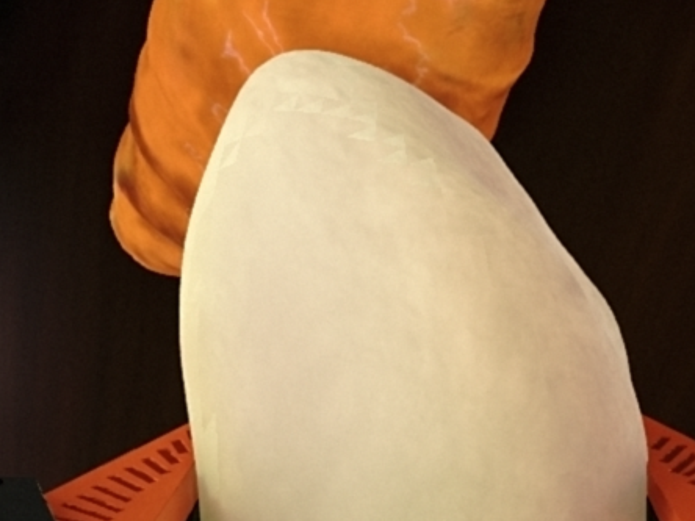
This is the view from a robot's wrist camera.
From the spot at pixel column 165, row 150, how far is the pale bun at column 481, row 402, in centimetres? A rough figure will do. Write numbers in words. Eleven centimetres
Out of the pale bun at column 481, row 402 and the spot at pixel column 8, row 99, which one is the farther away? The spot at pixel column 8, row 99
distance from the spot at pixel column 244, row 348 to the spot at pixel column 564, row 93, in centimetres? A rough figure will do. Write numbers in words. Twelve centimetres
